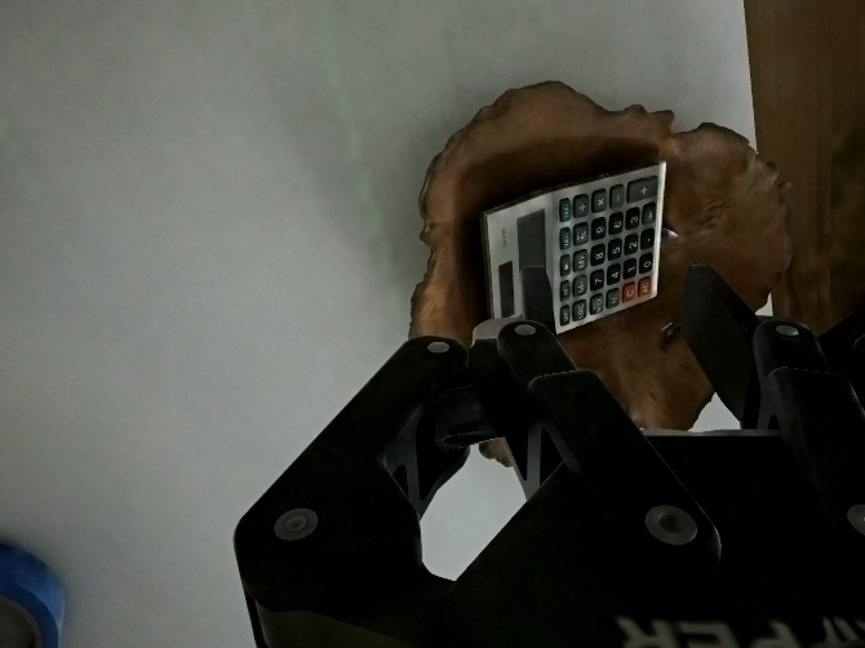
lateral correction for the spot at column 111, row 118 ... left
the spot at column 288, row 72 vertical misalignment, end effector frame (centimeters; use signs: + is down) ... -4.8
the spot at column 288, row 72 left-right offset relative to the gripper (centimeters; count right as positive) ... -13.7
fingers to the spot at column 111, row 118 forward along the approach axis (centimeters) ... 11.3
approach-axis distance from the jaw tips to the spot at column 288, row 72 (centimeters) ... 15.4
